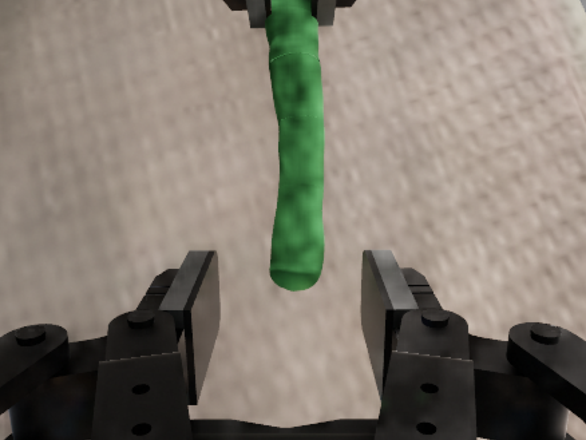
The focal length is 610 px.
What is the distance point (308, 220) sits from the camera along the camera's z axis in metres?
0.155

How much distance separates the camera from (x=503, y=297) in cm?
21.6

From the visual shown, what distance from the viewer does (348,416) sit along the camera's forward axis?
0.205 meters

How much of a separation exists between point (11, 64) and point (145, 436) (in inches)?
8.52

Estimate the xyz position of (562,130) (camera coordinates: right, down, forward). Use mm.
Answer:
(104, -35, 235)

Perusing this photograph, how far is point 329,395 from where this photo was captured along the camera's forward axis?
0.207 m

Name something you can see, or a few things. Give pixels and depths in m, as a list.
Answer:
- green stick (297, 242): 0.153 m

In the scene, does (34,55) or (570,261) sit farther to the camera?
(34,55)

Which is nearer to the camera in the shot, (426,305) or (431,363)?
(431,363)

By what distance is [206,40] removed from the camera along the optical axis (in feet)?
0.814

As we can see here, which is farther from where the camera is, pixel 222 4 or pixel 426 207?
pixel 222 4

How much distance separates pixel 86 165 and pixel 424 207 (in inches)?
5.10

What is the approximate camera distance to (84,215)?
0.227m

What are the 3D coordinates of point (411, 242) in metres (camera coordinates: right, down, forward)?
(0.043, 0.008, 0.222)

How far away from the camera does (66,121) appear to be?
0.238m

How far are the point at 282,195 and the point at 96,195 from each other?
101 millimetres

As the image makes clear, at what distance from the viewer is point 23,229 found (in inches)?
8.87

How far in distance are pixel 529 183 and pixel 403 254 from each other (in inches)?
2.19
